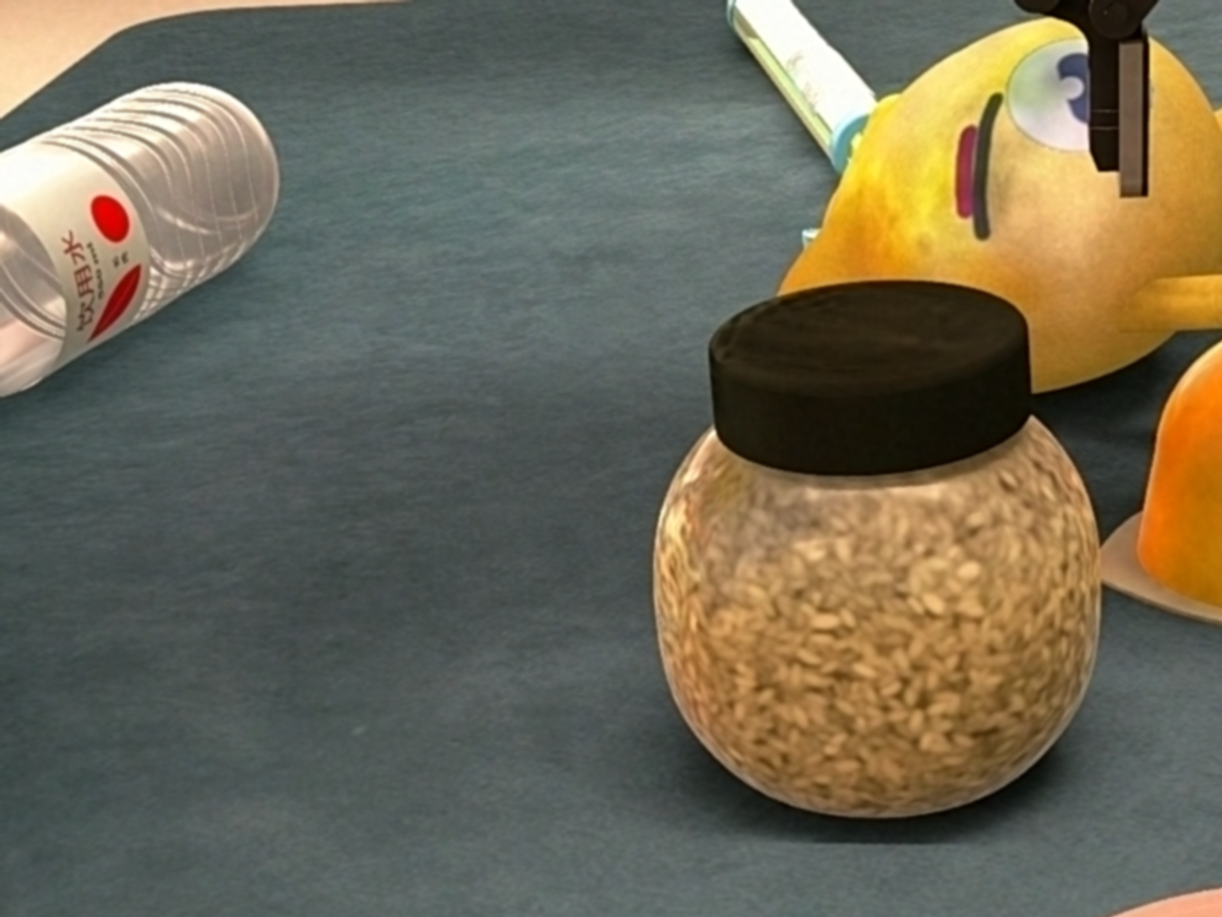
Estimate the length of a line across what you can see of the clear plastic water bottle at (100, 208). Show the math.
Actual size: about 6.7 cm
Edge pixels: (53, 129), (159, 308)
Size in pixels = sqrt((159 - 53)^2 + (308 - 129)^2) = 208 px
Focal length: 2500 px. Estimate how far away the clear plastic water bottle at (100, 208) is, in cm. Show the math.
Distance from the camera = focal length * actual size / size in pixels = 2500 * 6.7 / 208 = 80.5 cm
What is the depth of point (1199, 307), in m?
0.675
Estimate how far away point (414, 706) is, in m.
0.582
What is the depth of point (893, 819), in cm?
52.3
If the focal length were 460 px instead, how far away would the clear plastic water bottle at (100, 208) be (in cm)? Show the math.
Distance from the camera = focal length * actual size / size in pixels = 460 * 6.7 / 208 = 14.8 cm
